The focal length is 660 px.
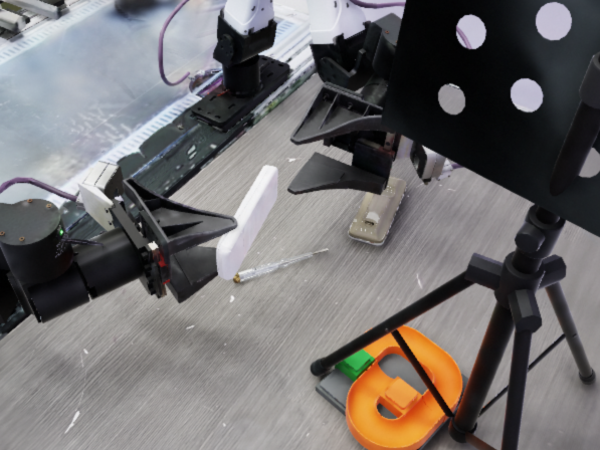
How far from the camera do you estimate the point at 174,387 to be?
749 millimetres

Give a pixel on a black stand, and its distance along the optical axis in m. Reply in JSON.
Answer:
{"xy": [542, 141], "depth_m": 0.418}

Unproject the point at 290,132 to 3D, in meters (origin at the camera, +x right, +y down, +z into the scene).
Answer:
(-0.015, -0.151, 1.070)

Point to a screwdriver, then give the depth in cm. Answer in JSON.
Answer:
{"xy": [267, 269], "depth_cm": 85.7}

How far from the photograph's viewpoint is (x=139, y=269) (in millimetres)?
659

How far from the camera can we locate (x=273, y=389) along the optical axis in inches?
29.43

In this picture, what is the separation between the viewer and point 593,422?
2.364 feet

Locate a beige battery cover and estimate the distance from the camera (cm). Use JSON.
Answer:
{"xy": [369, 216], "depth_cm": 90.4}

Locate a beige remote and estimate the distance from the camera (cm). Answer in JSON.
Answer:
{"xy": [373, 237], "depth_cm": 88.5}

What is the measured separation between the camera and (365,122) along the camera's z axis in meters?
0.738

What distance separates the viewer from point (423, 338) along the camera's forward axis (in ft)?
2.506

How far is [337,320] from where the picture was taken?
0.813 m

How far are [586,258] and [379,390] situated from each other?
0.361 meters

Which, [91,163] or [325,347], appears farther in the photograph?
[91,163]

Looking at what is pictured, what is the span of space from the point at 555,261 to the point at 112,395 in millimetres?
495

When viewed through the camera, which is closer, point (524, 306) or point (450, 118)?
point (450, 118)

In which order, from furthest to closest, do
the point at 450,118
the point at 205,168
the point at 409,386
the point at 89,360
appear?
the point at 205,168 > the point at 89,360 > the point at 409,386 > the point at 450,118

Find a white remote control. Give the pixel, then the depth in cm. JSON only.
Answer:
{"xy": [264, 198], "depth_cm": 71.8}

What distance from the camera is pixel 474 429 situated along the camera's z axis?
67.4 cm

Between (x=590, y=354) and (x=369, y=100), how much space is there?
0.399 m

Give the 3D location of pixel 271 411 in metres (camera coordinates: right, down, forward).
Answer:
(-0.031, 0.205, 0.729)

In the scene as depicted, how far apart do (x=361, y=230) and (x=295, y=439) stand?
0.300m
